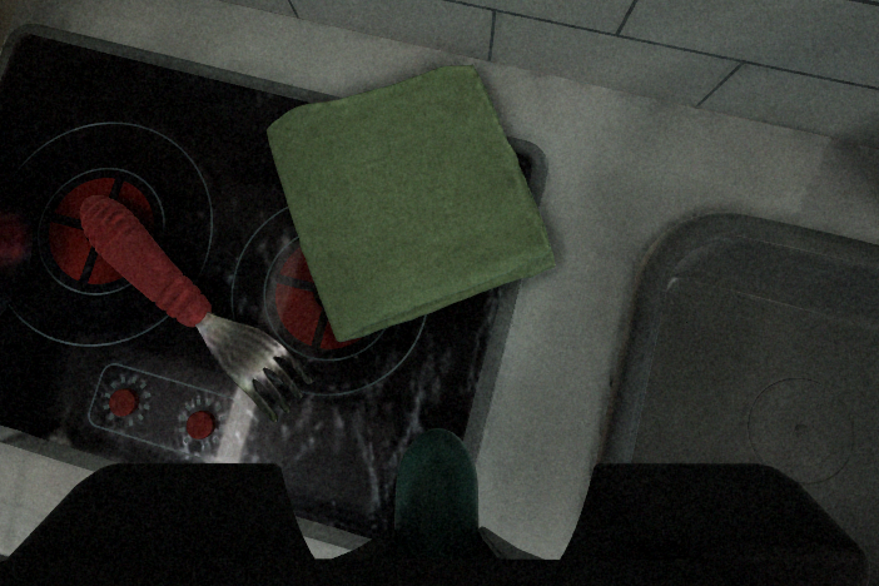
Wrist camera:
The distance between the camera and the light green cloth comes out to 20.7 cm.
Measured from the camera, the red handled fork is 19.6 cm away.
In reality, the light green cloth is 10.5 cm wide.
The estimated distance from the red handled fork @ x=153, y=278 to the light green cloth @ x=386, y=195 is 10.6 cm.
